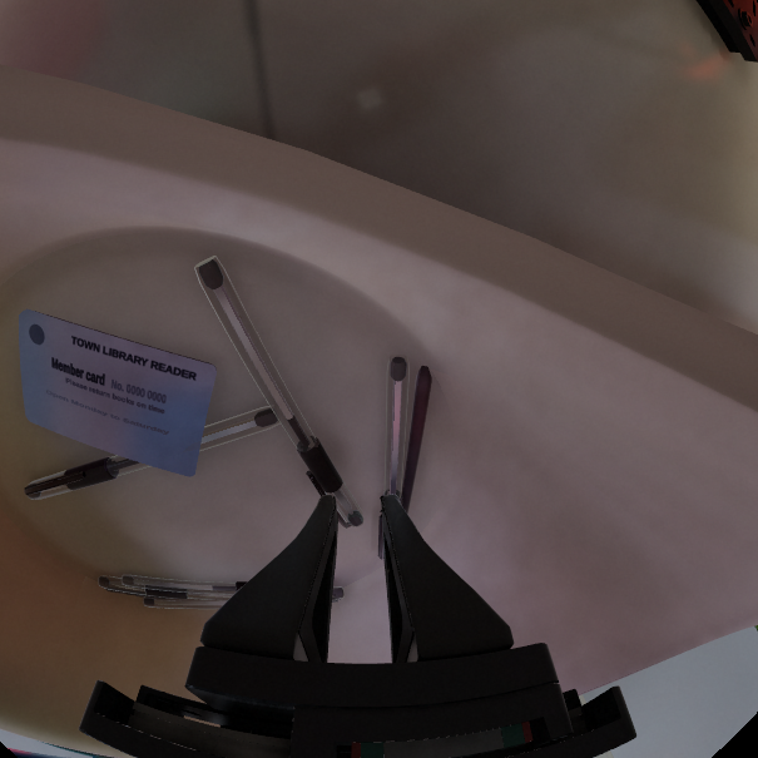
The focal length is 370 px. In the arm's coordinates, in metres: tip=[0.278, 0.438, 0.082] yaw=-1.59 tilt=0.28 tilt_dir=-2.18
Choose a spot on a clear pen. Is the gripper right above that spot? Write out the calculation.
Clear pen: at (222, 293)
Where the gripper would land: (342, 440)
Gap right in the image ≈ -0.036 m
Gap up in the image ≈ 0.075 m
Image right, in the arm's axes = (cos(yaw), sin(yaw)) = (cos(-1.59), sin(-1.59)) = (-0.019, -1.000)
Image up, in the arm's axes = (-sin(yaw), cos(yaw)) = (1.000, -0.019)
Move = gap right * image right + gap up * image up = -0.036 * (-0.019, -1.000) + 0.075 * (1.000, -0.019) = (0.076, 0.035) m
Goal = tip + move = (0.278, 0.438) + (0.076, 0.035) = (0.354, 0.473) m
Length of the move = sqrt(0.076^2 + 0.035^2) = 0.084 m
Lined up (within 0.02 m)? 0.084 >= 0.02, so no
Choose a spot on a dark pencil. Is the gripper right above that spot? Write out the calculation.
Dark pencil: at (420, 397)
Where the gripper would land: (342, 440)
Gap right in the image ≈ 0.032 m
Gap up in the image ≈ 0.023 m
Image right, in the arm's axes = (cos(yaw), sin(yaw)) = (cos(-1.59), sin(-1.59)) = (-0.019, -1.000)
Image up, in the arm's axes = (-sin(yaw), cos(yaw)) = (1.000, -0.019)
Move = gap right * image right + gap up * image up = 0.032 * (-0.019, -1.000) + 0.023 * (1.000, -0.019) = (0.022, -0.032) m
Goal = tip + move = (0.278, 0.438) + (0.022, -0.032) = (0.300, 0.406) m
Length of the move = sqrt(0.022^2 + (-0.032)^2) = 0.039 m
Lined up (within 0.02 m)? 0.039 >= 0.02, so no
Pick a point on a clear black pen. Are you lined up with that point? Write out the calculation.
Clear black pen: at (396, 420)
Where the gripper would land: (342, 440)
Gap right in the image ≈ 0.021 m
Gap up in the image ≈ 0.014 m
Image right, in the arm's axes = (cos(yaw), sin(yaw)) = (cos(-1.59), sin(-1.59)) = (-0.019, -1.000)
Image up, in the arm's axes = (-sin(yaw), cos(yaw)) = (1.000, -0.019)
Move = gap right * image right + gap up * image up = 0.021 * (-0.019, -1.000) + 0.014 * (1.000, -0.019) = (0.014, -0.021) m
Goal = tip + move = (0.278, 0.438) + (0.014, -0.021) = (0.292, 0.417) m
Length of the move = sqrt(0.014^2 + (-0.021)^2) = 0.025 m
Lined up (within 0.02 m)? 0.025 >= 0.02, so no
